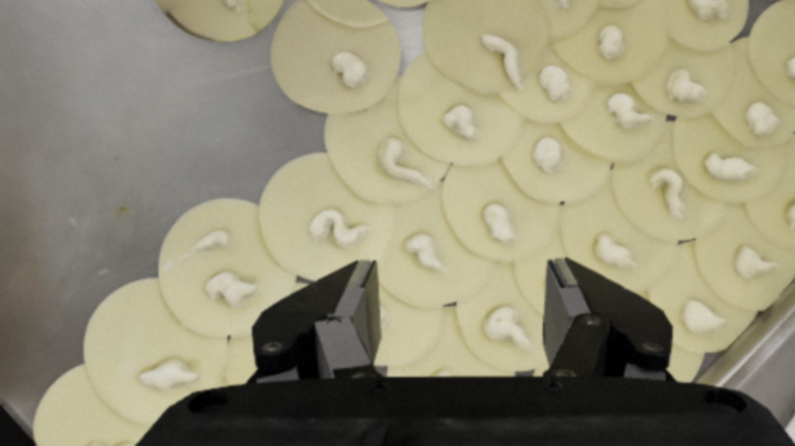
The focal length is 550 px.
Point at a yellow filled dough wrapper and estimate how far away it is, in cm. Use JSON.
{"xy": [343, 35], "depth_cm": 37.5}
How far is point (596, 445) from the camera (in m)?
0.07
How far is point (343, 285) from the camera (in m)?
0.15
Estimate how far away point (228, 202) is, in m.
0.36
